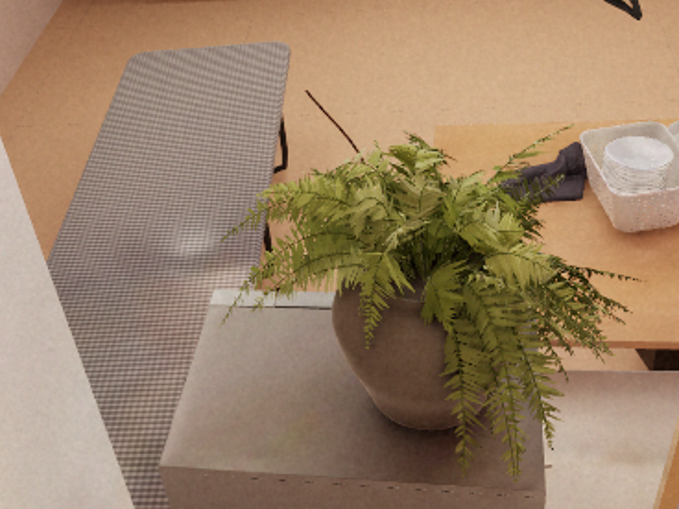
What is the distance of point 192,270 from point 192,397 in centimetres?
107.1

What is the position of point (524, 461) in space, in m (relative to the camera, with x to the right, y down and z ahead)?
(0.209, 0.235, 1.137)

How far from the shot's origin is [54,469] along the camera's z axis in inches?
51.28

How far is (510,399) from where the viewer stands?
103.4 centimetres

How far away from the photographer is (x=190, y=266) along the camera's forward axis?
2.31 meters

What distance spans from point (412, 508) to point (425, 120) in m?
2.38

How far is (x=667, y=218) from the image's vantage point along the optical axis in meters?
1.68

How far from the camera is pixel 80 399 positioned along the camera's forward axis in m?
1.38

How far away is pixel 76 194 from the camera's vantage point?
101.52 inches

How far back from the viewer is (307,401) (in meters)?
1.23

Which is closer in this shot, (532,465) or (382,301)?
(382,301)

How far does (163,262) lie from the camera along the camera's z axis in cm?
232.8

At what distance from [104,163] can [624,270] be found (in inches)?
61.35

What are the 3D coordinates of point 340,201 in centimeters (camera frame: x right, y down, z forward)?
(0.1, -5.9, 108.9)

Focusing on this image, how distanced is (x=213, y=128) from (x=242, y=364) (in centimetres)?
158.3

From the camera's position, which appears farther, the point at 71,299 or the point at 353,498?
the point at 71,299

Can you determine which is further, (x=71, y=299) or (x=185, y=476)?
(x=71, y=299)
